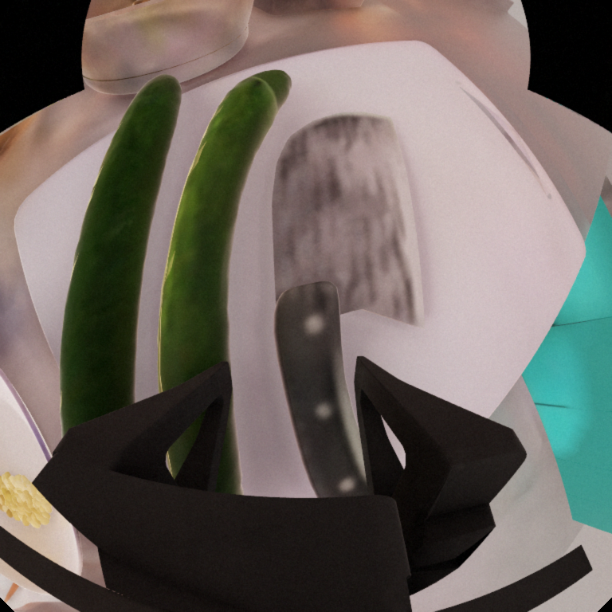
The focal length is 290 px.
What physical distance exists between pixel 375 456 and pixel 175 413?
6.7 centimetres

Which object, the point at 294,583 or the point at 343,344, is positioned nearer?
the point at 294,583

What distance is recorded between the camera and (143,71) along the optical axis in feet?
0.485

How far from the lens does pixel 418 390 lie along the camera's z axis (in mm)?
73

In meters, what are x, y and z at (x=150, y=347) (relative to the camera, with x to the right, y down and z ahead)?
(-0.082, 0.022, 0.137)

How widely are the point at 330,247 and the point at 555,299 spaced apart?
0.724 ft

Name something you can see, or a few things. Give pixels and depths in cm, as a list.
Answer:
- green cucumber (121, 222): 11.5 cm
- cleaver (351, 233): 15.4 cm

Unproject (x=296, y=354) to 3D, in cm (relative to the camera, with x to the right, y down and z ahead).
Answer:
(-0.4, 2.1, 12.5)

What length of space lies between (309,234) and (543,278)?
21.2 cm

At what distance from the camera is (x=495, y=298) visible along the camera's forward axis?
0.591 ft

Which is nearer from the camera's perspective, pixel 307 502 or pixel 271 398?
pixel 307 502

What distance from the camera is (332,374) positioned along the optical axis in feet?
0.415

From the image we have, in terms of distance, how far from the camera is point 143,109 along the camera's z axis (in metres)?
0.123

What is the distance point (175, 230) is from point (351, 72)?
8.22 inches

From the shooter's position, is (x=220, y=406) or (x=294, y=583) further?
(x=220, y=406)

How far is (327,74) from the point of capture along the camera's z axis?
0.621ft

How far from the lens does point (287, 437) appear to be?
0.142m

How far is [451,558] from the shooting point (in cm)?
5.3
